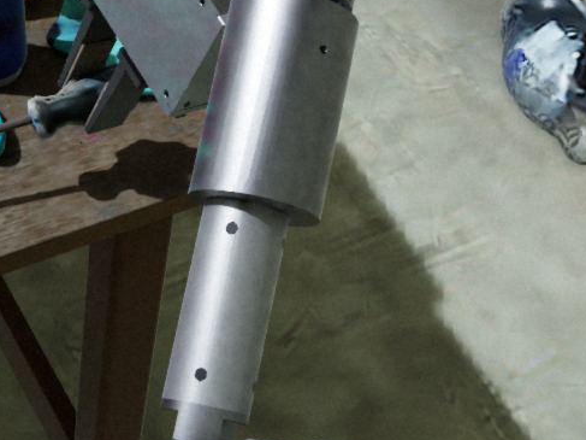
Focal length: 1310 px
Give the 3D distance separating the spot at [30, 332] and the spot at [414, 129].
0.85m
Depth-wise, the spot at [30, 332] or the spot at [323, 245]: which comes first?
The spot at [30, 332]
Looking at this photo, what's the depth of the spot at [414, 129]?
2.08m
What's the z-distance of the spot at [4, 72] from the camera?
0.89m
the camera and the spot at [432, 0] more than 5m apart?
No
